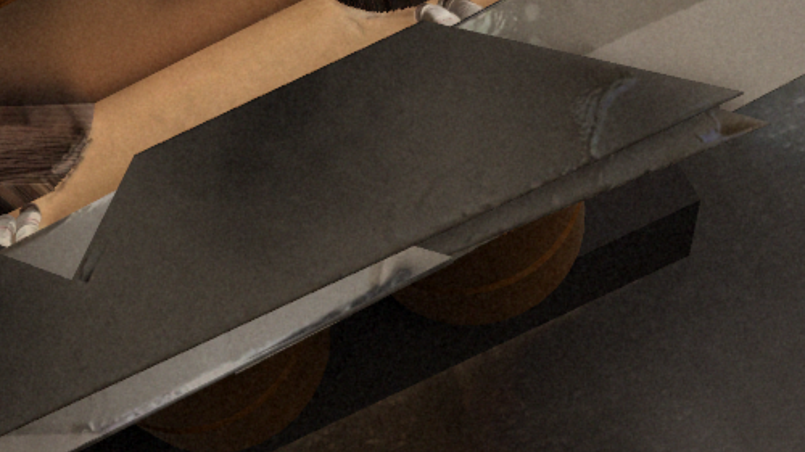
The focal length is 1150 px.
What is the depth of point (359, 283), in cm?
44.6
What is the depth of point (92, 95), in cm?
55.2
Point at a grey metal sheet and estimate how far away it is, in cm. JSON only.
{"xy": [668, 152], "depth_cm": 44.2}
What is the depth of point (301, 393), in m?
0.854
